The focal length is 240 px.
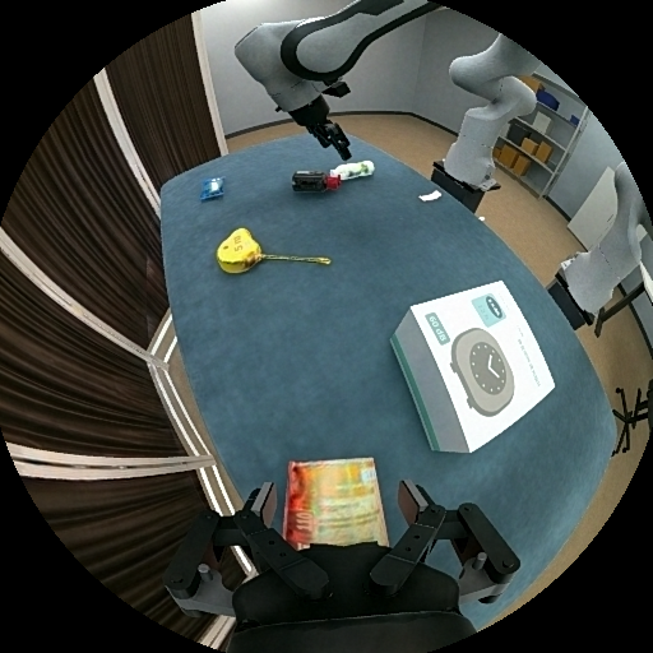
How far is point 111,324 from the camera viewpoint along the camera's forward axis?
25.14 inches

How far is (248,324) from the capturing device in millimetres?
327

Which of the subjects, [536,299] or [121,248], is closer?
[536,299]

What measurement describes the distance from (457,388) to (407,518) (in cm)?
13.2

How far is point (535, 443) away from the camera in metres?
0.238

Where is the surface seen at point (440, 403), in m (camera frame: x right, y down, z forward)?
(0.118, 0.080, 0.214)

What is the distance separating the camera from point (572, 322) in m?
0.378

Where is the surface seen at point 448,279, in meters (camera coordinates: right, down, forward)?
(0.212, -0.081, 0.368)

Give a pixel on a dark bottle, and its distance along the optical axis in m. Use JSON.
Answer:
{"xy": [300, 180], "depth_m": 0.435}

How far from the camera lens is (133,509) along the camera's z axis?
0.296 m

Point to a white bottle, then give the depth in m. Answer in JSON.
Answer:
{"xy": [360, 167], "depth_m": 0.482}

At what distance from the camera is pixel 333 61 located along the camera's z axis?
6.12 inches

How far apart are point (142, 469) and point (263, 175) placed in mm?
855

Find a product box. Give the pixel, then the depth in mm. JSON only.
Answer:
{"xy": [476, 347], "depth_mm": 215}

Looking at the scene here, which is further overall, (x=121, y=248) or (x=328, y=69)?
(x=121, y=248)

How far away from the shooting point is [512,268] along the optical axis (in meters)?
0.391

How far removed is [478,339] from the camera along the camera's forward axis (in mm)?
219

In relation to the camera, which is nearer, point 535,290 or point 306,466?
point 306,466

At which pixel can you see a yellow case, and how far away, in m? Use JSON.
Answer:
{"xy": [239, 246], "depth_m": 0.358}

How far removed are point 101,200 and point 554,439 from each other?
1310 mm

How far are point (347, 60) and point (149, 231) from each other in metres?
0.936
